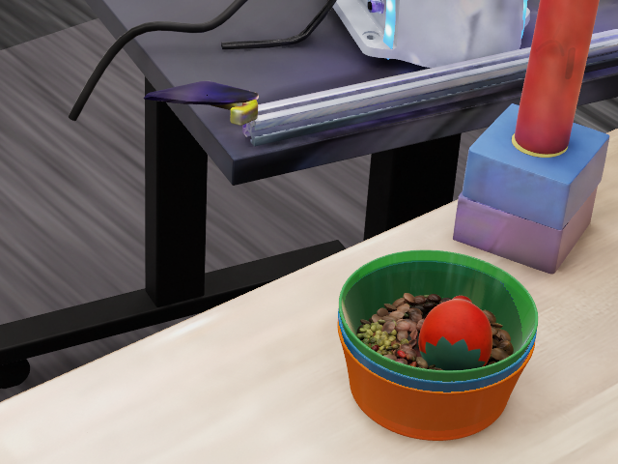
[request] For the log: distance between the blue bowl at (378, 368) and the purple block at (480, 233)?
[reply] 22.0 cm
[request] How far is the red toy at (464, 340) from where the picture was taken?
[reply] 98.6 cm
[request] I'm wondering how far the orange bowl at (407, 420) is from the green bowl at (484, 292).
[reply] 10.8 cm
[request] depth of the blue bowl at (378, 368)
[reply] 96.8 cm
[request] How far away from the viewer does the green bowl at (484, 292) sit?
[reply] 104.7 cm
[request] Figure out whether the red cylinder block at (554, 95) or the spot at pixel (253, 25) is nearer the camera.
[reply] the red cylinder block at (554, 95)
